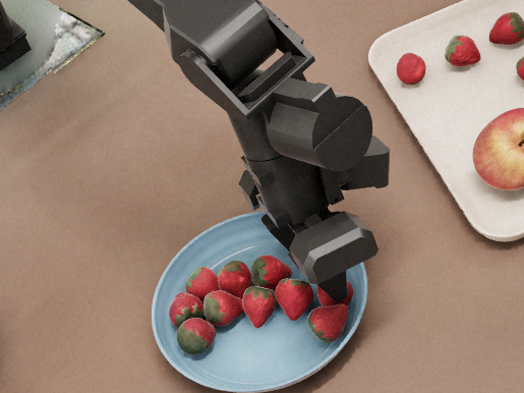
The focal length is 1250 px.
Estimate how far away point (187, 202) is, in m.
1.249
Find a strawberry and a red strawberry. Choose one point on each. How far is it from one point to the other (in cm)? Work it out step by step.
Strawberry: at (194, 338), depth ≈ 110.4 cm
Red strawberry: at (415, 66), depth ≈ 124.7 cm
Gap in the image plane ≈ 34.0 cm
Depth gap = 124.7 - 110.4 = 14.3 cm
Distance = √(gap in the image plane² + depth gap²) = √(34.0² + 14.3²) = 36.9 cm
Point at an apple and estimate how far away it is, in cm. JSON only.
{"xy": [500, 152], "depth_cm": 112.1}
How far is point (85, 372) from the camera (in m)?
1.153
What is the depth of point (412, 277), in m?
1.130
